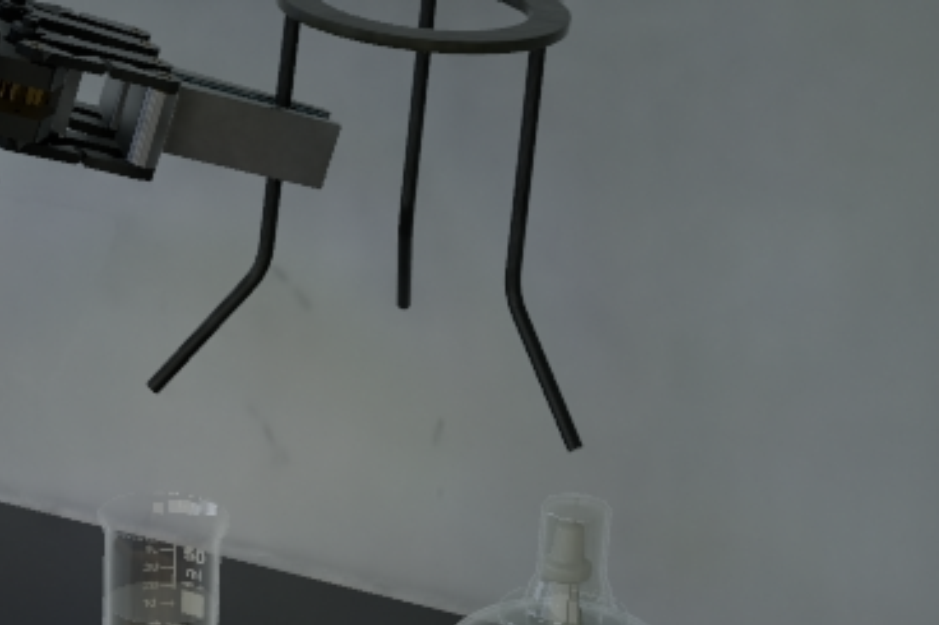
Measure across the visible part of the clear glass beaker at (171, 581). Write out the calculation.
Actual size ~ 4.5 cm
Edge pixels: (104, 581), (219, 581)
Apparent size = 219 - 104 = 115 px
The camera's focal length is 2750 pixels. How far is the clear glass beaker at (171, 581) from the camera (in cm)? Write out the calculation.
Depth = focal length * actual size / apparent size = 2750 * 4.5 / 115 = 107.6 cm
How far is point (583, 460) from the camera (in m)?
1.13
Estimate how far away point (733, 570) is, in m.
1.11
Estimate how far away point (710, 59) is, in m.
1.05
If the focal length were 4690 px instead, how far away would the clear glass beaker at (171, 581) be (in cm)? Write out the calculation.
Depth = focal length * actual size / apparent size = 4690 * 4.5 / 115 = 183.5 cm
